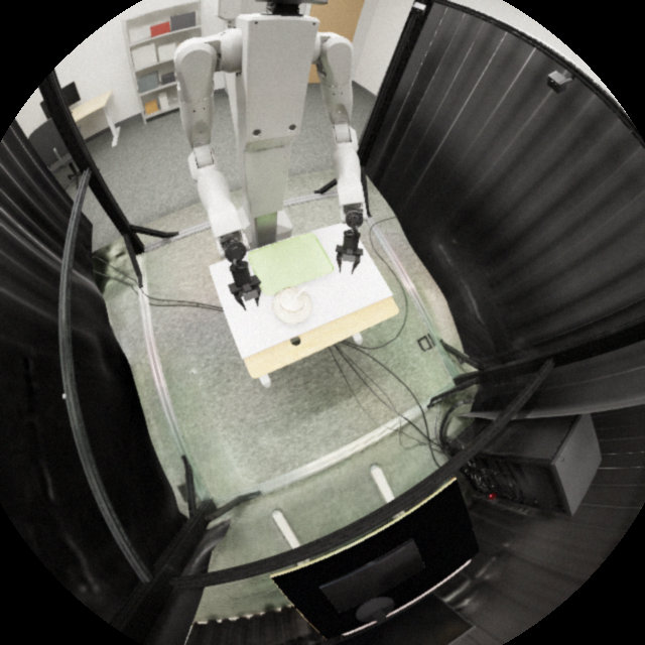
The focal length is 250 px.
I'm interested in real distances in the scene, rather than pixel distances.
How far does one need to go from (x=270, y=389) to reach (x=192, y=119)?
1518mm

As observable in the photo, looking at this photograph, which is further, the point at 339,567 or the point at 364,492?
the point at 364,492

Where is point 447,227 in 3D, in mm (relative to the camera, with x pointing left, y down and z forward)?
(-963, -731, 1700)

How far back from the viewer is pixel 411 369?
1825 mm

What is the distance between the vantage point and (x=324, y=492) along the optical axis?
4.747 feet

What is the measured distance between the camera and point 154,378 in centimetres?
146.0

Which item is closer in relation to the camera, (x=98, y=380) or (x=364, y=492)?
(x=98, y=380)

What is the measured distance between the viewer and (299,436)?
1546 millimetres

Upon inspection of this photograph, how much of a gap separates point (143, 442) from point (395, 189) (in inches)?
111.67

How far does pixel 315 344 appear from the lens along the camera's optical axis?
3.768ft

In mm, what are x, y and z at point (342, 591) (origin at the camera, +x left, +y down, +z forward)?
(-84, 1143, 646)

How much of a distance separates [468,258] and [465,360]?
77.2 centimetres

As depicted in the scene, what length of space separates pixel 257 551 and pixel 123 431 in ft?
3.92

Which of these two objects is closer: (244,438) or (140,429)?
(140,429)

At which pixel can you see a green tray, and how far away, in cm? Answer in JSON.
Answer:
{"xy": [267, 261], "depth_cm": 121.1}

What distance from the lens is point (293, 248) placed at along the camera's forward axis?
1260 millimetres

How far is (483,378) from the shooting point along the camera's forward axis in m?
1.51

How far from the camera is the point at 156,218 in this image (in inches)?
72.99
